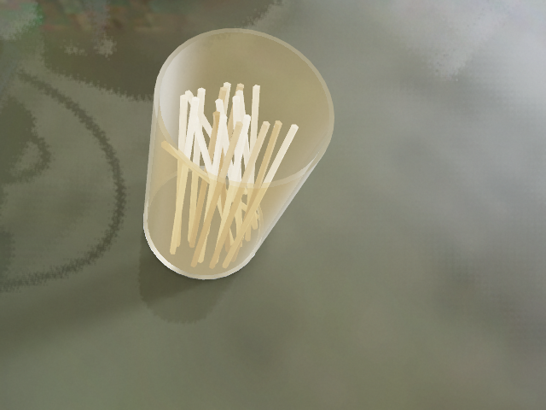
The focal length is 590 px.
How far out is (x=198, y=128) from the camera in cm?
15.4

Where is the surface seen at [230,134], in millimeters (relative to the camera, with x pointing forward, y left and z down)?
(169, 12, -20)

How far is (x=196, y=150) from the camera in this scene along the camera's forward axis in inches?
6.62

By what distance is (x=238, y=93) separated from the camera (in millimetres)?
157

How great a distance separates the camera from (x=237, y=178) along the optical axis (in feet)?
0.58

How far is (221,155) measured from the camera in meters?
0.16

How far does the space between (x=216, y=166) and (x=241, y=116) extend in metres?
0.02

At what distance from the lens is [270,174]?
0.551ft

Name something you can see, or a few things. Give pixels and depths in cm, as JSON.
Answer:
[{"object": "thin sticks", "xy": [241, 126], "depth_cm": 15.2}]

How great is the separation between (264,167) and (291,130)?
0.64 inches

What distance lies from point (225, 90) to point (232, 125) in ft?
0.05

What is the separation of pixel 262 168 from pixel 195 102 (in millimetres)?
29

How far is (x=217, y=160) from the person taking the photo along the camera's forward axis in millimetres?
162

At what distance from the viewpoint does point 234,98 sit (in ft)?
0.51

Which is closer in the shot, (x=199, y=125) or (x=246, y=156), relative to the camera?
(x=199, y=125)

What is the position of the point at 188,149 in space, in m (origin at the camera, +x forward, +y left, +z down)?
(0.162, 0.023, -0.015)
